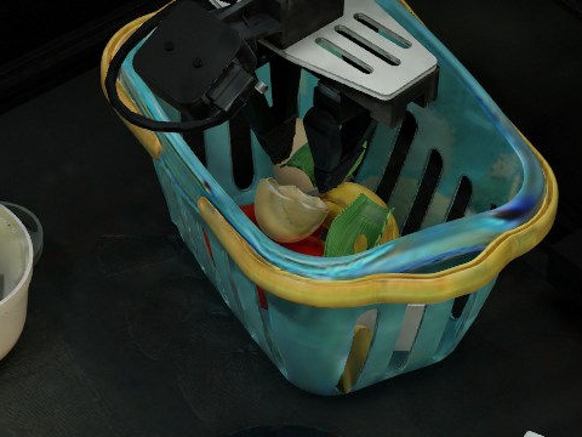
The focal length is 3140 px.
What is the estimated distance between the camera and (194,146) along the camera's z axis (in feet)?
6.271

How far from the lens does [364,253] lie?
1.647 metres

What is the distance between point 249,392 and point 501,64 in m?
0.342

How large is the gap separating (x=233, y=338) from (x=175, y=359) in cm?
3.8

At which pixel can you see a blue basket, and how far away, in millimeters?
[296, 344], 1704 millimeters

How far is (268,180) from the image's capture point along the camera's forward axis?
1.815 metres

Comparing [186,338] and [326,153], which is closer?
[326,153]

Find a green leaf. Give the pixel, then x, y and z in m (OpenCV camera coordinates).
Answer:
[367,213], at (0.044, -0.003, 1.804)

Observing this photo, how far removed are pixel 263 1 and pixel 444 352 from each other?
10.49 inches

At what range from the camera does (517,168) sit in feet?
5.653

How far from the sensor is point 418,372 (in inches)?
69.79

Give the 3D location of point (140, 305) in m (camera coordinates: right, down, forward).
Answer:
(-0.087, 0.050, 1.803)

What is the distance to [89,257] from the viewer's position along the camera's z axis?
183.1 centimetres

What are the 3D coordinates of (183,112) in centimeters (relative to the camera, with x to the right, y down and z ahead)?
(-5.4, -5.4, 159.2)

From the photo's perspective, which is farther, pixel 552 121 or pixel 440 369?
pixel 552 121

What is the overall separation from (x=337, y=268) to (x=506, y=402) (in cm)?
17.1

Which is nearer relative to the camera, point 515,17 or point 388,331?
point 388,331

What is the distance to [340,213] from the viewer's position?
1803mm

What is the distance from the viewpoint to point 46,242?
6.034ft
